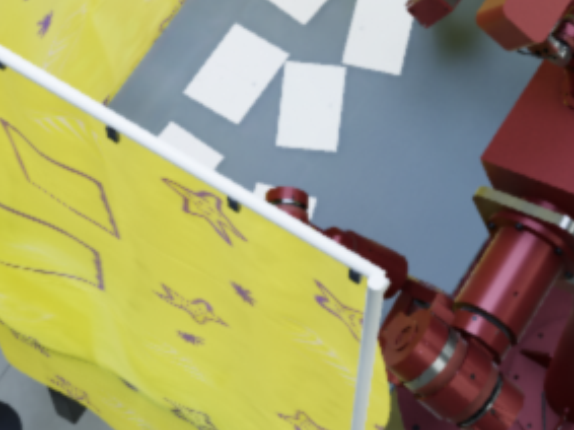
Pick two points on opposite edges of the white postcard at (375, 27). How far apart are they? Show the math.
Real size ~ 9.4 cm
Endpoints: (351, 22), (409, 36)
Size in the image = sqrt((409 - 351)**2 + (36 - 22)**2) = 60 px
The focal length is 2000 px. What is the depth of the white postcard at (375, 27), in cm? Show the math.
Distance from the camera = focal length * real size / size in the image = 2000 * 9.4 / 60 = 313.3 cm
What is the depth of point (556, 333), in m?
3.473
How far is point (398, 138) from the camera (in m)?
3.064
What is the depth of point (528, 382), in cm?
342.6
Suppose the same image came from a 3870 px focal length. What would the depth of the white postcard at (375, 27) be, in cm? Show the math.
Distance from the camera = focal length * real size / size in the image = 3870 * 9.4 / 60 = 606.3 cm
